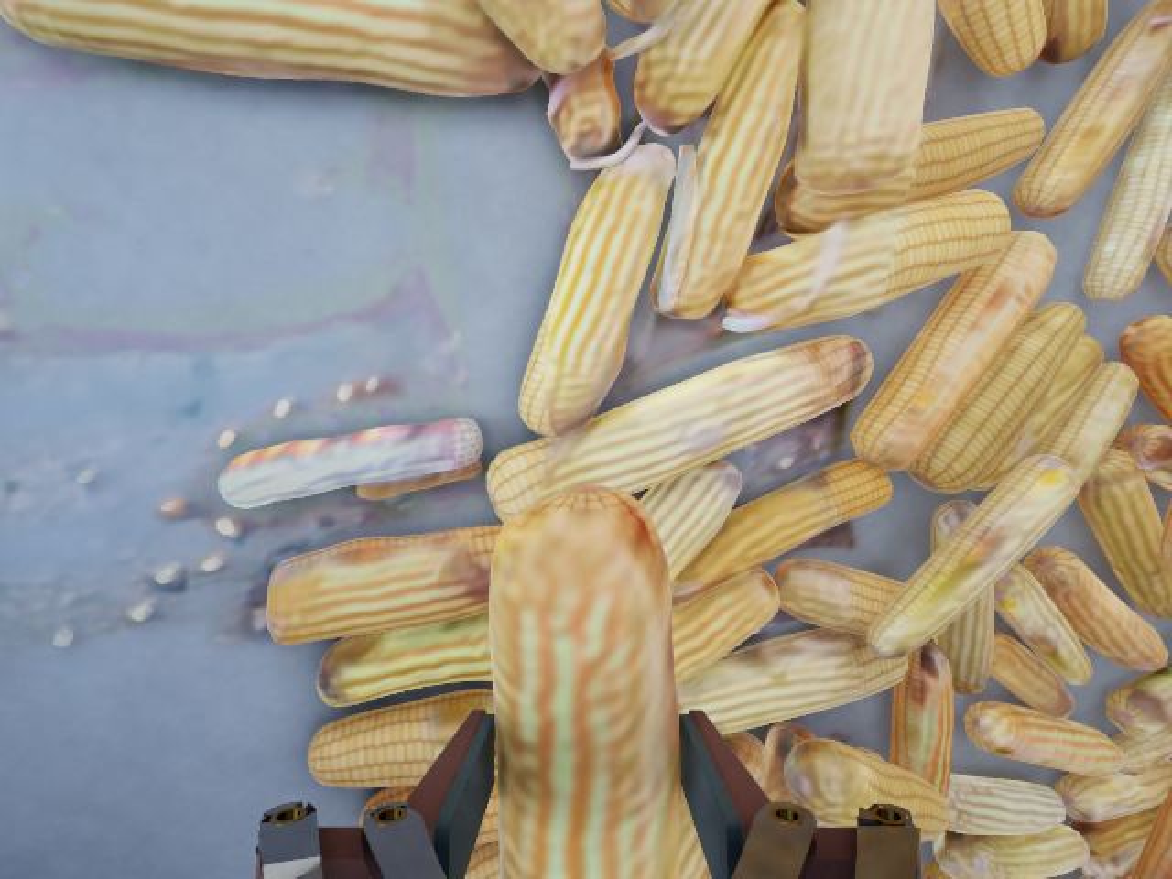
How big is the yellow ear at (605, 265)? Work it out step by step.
Actual span ~ 15.0 cm
Edge pixels: (552, 437), (643, 144)
Apparent span = sqrt((643 - 552)**2 + (437 - 144)**2) = 307 px
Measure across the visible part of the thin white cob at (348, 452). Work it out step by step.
Actual span ~ 2.5 cm
Edge pixels: (345, 435), (354, 484)
Apparent span = sqrt((354 - 345)**2 + (484 - 435)**2) = 50 px
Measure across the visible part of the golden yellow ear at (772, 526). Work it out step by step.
Actual span ~ 3.7 cm
Edge pixels: (757, 498), (785, 551)
Apparent span = sqrt((785 - 757)**2 + (551 - 498)**2) = 60 px
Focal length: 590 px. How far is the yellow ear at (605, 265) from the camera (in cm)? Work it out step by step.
Depth = focal length * actual span / apparent span = 590 * 15.0 / 307 = 28.8 cm
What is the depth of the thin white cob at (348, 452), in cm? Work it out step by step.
Depth = focal length * actual span / apparent span = 590 * 2.5 / 50 = 29.5 cm
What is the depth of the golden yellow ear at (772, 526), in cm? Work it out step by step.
Depth = focal length * actual span / apparent span = 590 * 3.7 / 60 = 36.4 cm
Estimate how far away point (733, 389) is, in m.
0.326
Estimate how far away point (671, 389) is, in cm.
33.0
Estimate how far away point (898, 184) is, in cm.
32.8
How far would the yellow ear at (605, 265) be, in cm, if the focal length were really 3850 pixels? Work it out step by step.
Depth = focal length * actual span / apparent span = 3850 * 15.0 / 307 = 188.1 cm
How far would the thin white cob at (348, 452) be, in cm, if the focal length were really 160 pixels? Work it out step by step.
Depth = focal length * actual span / apparent span = 160 * 2.5 / 50 = 8.0 cm
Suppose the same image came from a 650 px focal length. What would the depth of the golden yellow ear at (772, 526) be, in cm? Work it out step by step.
Depth = focal length * actual span / apparent span = 650 * 3.7 / 60 = 40.1 cm
